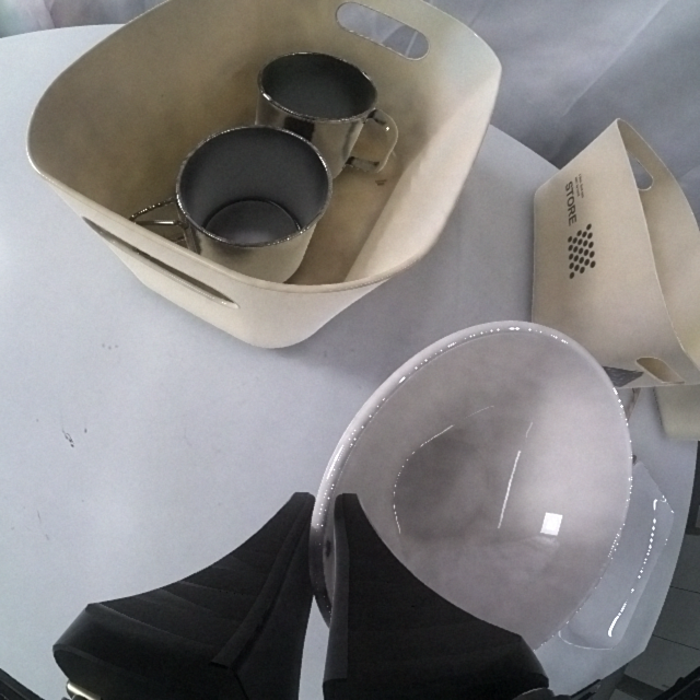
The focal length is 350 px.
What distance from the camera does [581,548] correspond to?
0.321ft

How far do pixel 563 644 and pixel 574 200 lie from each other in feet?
1.65

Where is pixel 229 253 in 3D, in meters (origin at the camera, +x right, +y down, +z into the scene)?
(-0.062, -0.049, 0.165)

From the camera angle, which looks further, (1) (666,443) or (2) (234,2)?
(1) (666,443)

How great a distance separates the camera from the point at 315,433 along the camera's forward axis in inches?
8.89

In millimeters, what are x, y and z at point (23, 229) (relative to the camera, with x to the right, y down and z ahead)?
(-268, -99, 181)

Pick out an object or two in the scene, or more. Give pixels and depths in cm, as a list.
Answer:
- steel mug [313, 111]: 24.6 cm

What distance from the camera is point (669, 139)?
0.911 ft

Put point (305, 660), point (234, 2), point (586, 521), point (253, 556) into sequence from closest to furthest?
1. point (253, 556)
2. point (586, 521)
3. point (234, 2)
4. point (305, 660)

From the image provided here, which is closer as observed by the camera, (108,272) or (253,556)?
(253,556)

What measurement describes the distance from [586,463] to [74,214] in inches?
14.02

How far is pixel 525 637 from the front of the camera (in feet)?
0.27

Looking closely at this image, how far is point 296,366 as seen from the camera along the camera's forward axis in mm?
230

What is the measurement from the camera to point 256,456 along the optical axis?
0.696ft

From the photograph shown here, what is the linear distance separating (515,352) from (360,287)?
55 millimetres

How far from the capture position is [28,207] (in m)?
0.18

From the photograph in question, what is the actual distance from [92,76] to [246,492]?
9.93 inches

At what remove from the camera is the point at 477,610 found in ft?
0.33
